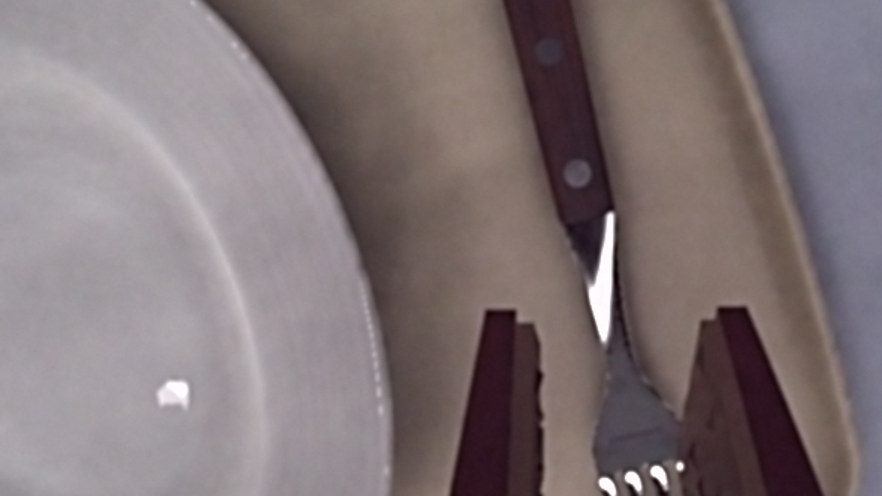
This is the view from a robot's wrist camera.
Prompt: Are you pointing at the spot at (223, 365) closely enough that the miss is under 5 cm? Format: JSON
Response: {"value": false}

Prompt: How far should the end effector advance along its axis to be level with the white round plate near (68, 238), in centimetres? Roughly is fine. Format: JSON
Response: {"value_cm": 7}

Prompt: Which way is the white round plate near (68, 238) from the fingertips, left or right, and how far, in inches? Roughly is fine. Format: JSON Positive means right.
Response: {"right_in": -5}

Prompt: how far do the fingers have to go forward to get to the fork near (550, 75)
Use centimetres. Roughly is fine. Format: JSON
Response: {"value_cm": 8}

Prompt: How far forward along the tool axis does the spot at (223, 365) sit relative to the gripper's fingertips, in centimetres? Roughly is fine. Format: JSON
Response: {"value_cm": 6}

